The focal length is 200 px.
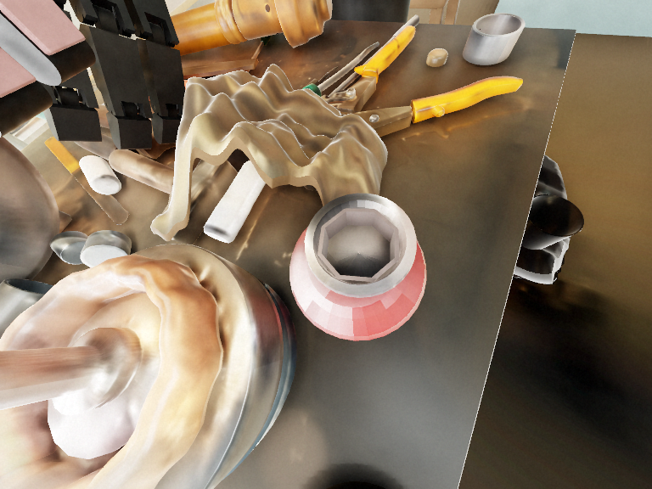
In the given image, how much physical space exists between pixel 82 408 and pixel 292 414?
0.327ft

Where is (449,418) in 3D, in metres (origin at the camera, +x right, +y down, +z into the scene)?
(0.071, 0.100, 0.115)

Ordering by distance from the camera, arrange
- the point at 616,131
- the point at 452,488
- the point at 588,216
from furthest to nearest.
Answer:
the point at 616,131, the point at 588,216, the point at 452,488

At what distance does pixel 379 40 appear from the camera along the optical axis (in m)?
0.282

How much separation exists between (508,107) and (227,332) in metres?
0.304

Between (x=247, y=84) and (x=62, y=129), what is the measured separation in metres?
0.152

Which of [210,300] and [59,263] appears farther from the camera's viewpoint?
[59,263]

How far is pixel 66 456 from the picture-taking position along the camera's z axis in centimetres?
7.3

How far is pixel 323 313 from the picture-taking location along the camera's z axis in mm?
80

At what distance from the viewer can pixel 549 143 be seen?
3.370 feet

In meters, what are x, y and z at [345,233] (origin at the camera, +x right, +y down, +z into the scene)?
(0.008, -0.004, 0.084)

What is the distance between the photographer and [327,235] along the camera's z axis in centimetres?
7.9

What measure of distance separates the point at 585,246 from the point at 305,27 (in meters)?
1.245

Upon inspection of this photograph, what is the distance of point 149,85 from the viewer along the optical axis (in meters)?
0.191

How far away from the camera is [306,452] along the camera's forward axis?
0.119 m

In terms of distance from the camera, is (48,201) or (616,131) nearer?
(48,201)

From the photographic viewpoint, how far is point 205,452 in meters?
0.069

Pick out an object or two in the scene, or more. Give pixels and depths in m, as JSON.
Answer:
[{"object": "brown cloth rag", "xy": [318, 137], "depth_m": 0.176}, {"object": "metal sleeve", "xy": [497, 38], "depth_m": 0.205}, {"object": "orange handled cutters", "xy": [351, 103], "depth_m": 0.212}]
